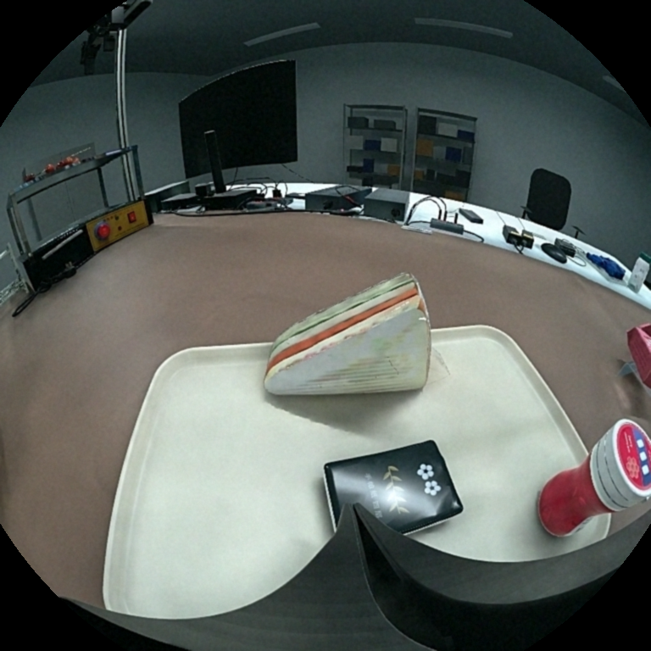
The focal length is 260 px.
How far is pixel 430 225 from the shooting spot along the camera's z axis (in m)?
0.639

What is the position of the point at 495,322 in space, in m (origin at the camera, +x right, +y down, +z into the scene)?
(0.221, -0.004, 0.292)

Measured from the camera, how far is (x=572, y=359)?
230 mm

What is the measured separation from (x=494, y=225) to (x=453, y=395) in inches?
33.17

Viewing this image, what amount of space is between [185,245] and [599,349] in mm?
821

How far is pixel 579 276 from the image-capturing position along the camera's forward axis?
44.3 centimetres

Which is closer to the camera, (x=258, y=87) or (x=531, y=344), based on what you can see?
(x=531, y=344)

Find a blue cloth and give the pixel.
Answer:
(613, 267)

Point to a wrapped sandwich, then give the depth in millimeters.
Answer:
[378, 326], 148 millimeters

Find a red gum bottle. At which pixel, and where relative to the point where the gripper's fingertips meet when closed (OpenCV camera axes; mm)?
(563, 503), offset (144, 37, -3)

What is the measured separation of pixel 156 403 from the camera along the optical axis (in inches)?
7.54

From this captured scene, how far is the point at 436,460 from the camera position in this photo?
139 millimetres

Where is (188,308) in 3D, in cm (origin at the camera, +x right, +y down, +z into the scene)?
(-18.3, -2.2, 31.9)

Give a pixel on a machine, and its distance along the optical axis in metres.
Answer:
(55, 261), 0.420 metres

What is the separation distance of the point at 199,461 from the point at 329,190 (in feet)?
2.701

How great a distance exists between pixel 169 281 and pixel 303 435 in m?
0.355

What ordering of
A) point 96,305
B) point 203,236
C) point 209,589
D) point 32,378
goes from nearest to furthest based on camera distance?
point 209,589 < point 32,378 < point 96,305 < point 203,236

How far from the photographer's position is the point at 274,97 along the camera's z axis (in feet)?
2.008

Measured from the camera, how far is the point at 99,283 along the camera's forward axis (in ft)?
1.332

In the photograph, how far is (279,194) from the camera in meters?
0.870

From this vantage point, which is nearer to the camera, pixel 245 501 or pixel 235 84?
pixel 245 501
